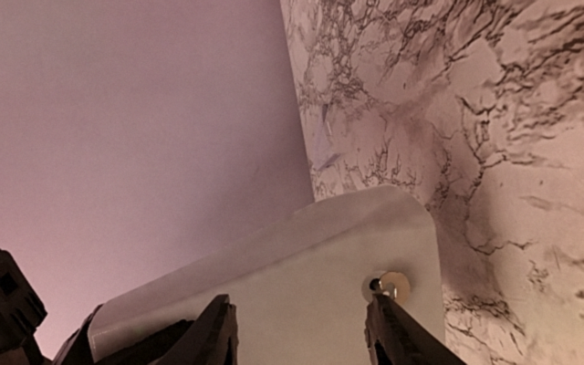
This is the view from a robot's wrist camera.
Lining my fingers up with the point at (x=548, y=36) takes a sideways move of 111 mm right.
From the end effector fingertips to the point at (x=541, y=4) it is 170 mm.
Seen from the wrist camera, the point at (x=548, y=36) sits off the gripper axis vertically, at 65 mm up.
The forward distance from the fingertips along the gripper's pointing direction to the point at (x=376, y=101) is 283 mm.
To bring the tool in line with the point at (x=376, y=101), nudge it right.
The remaining forward travel before the fingers are even with the point at (x=548, y=36) is 99 mm.
